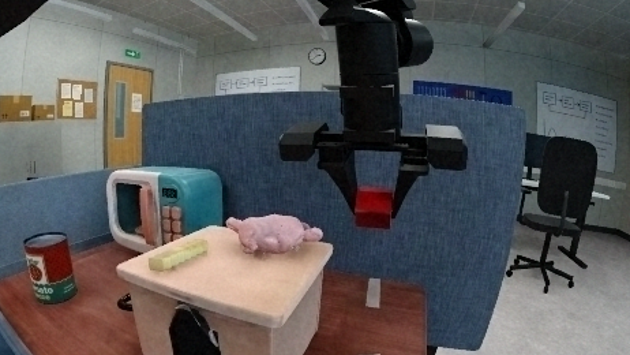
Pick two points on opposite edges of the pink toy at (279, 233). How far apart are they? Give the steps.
True size ≈ 7.6 cm
Endpoints: (238, 236), (321, 231)
Apparent size = √((321 − 238)² + (236 − 231)²) = 83 px
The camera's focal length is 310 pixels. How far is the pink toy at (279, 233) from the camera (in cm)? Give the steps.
Depth = focal length × true size / apparent size = 310 × 7.6 / 83 = 28.4 cm
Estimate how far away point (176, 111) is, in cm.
58.1
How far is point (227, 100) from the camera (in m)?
0.53
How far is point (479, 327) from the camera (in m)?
0.41
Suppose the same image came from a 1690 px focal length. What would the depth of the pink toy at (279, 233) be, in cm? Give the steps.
Depth = focal length × true size / apparent size = 1690 × 7.6 / 83 = 154.7 cm
